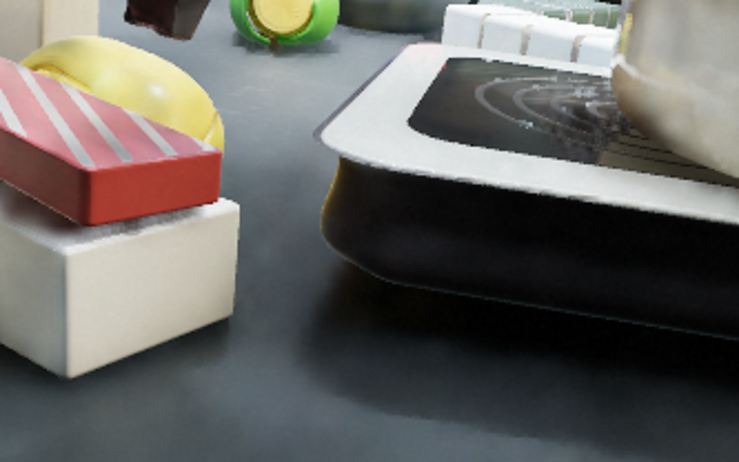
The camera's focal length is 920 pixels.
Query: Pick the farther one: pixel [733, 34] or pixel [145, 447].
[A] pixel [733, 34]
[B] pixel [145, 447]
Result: A
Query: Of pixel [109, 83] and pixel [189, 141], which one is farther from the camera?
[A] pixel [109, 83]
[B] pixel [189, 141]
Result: A
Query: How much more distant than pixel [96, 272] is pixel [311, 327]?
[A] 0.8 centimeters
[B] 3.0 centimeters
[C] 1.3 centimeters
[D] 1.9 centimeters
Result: B
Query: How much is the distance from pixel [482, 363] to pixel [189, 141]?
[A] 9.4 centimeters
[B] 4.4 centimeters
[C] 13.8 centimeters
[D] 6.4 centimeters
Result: D
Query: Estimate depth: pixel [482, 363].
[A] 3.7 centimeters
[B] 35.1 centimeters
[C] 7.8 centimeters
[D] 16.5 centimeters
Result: D
